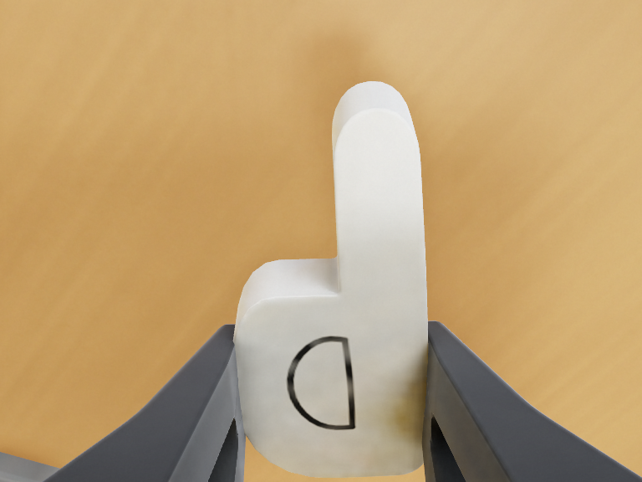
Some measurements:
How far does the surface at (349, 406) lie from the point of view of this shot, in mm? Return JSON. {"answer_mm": 110}
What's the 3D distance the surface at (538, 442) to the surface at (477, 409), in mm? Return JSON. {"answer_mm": 9}
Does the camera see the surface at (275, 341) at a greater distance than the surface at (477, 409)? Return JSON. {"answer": true}
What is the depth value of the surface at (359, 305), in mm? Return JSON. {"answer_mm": 100}
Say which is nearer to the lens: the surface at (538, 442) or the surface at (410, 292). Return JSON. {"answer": "surface at (538, 442)"}
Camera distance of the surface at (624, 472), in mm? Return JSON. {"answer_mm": 67}
